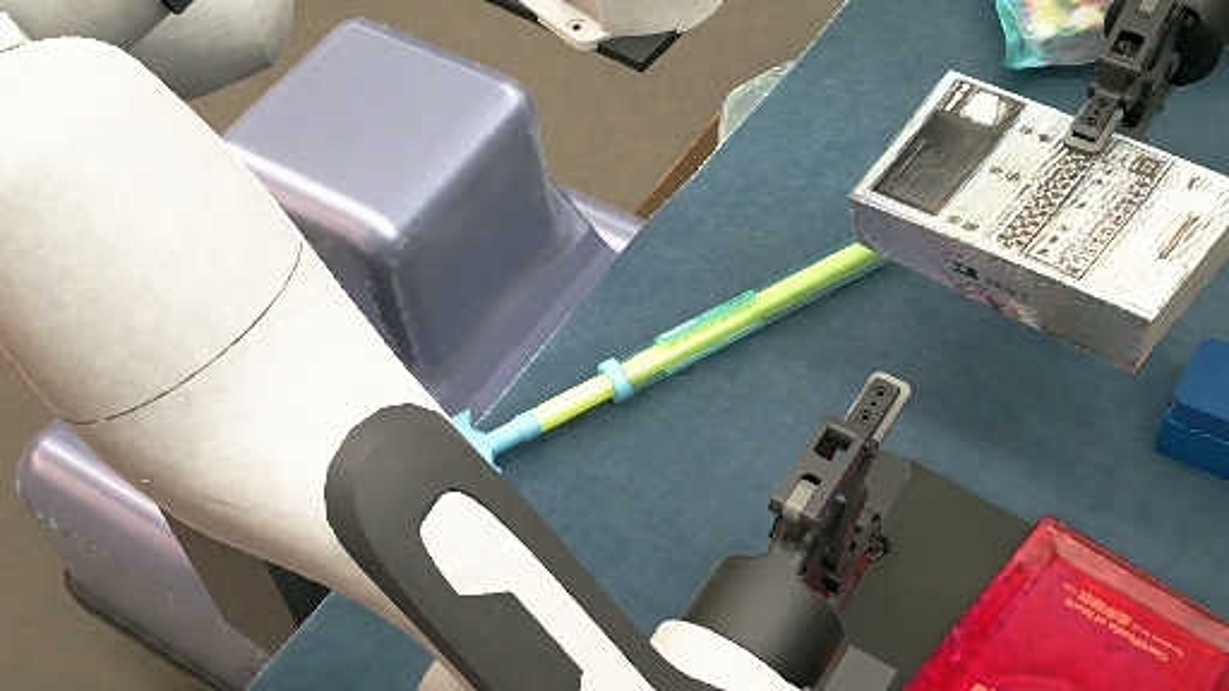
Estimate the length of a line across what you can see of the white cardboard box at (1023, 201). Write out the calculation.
True size ≈ 19.2 cm
Edges: (893, 139), (1204, 287)
Size in the image = √((1204 - 893)² + (287 - 139)²) = 344 px
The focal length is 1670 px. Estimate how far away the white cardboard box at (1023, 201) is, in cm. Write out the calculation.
Depth = focal length · true size / size in the image = 1670 · 19.2 / 344 = 93.2 cm
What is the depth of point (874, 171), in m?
0.96
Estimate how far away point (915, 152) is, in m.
0.97
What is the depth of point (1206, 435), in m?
1.05
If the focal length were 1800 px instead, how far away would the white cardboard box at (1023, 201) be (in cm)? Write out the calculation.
Depth = focal length · true size / size in the image = 1800 · 19.2 / 344 = 100.5 cm
